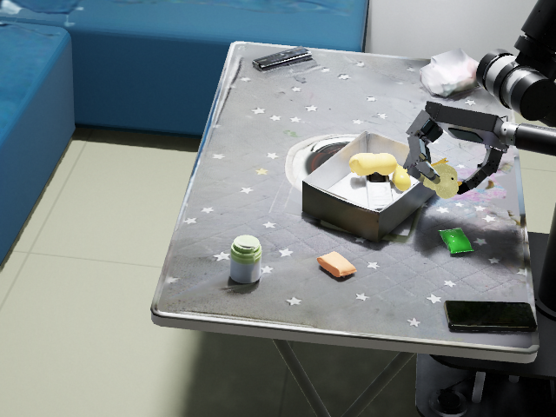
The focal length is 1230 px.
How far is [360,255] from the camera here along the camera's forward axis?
235.1 centimetres

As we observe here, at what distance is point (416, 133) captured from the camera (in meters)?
2.360

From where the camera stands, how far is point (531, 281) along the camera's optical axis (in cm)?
230.3

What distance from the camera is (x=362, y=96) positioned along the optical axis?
2917mm

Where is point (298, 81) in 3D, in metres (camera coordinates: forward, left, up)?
(2.970, -0.049, 0.306)

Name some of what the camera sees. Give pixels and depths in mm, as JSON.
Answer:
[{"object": "black phone", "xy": [455, 309], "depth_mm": 2200}, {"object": "crumpled plastic bag", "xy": [440, 76], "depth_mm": 2931}, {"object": "green packet", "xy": [453, 242], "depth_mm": 2365}, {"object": "yellow duck toy", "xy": [382, 168], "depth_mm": 2542}, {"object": "yellow plush chick", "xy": [445, 169], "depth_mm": 2388}, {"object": "dark rectangular slab", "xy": [280, 56], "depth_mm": 3042}]

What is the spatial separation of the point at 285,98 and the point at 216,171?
379 mm

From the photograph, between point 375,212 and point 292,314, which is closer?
point 292,314

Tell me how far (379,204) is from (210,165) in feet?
1.244

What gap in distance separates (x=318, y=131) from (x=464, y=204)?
16.02 inches

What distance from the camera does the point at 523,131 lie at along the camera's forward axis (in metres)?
2.273

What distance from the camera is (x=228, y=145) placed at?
2.686 meters

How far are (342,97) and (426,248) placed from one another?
63.7 cm

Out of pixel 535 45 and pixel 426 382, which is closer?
pixel 535 45

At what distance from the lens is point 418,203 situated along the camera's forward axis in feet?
8.205

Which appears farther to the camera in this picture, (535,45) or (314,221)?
(314,221)

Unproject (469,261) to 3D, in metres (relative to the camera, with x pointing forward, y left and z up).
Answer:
(2.355, -0.365, -0.100)

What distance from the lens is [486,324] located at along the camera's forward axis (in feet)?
7.113
